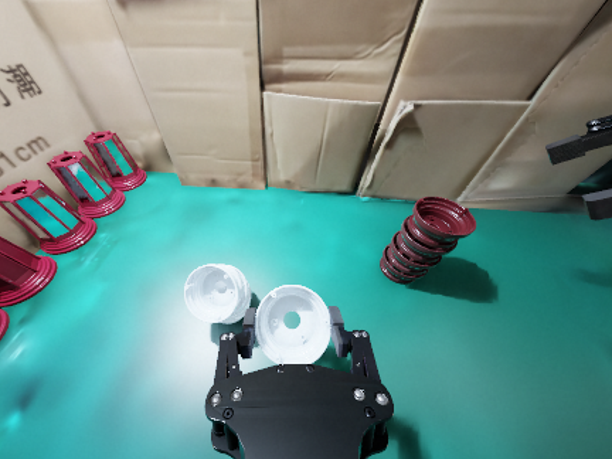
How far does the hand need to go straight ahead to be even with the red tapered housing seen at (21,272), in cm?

9.9 cm

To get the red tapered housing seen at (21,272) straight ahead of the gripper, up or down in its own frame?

Down

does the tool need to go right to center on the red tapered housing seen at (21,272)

No

